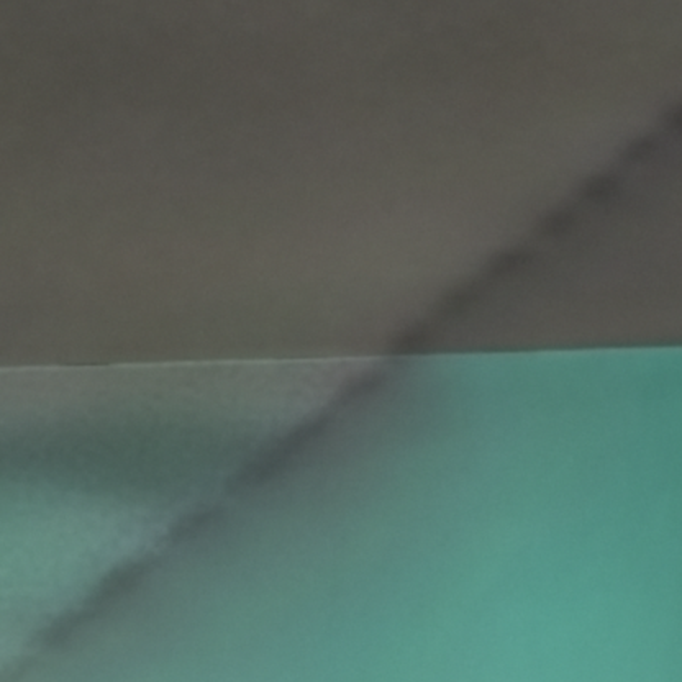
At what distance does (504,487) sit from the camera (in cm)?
35.7

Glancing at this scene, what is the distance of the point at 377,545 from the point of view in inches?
13.82

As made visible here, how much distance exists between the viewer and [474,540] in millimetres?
351

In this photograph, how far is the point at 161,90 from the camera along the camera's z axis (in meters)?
0.415

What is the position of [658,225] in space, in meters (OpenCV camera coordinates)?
(0.088, -0.032, 0.391)

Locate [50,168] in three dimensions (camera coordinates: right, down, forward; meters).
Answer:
(-0.078, -0.047, 0.403)

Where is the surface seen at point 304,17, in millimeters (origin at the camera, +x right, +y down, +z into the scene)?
(-11, -95, 426)

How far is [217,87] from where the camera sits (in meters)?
0.415

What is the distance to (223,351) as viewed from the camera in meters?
0.377

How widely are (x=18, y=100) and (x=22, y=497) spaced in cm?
11.9

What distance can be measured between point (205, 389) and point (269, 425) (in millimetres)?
19

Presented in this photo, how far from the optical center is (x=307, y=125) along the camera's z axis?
40.8cm

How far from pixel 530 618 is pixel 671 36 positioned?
0.603 ft

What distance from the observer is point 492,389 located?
0.369 meters

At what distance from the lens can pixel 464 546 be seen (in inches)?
13.78
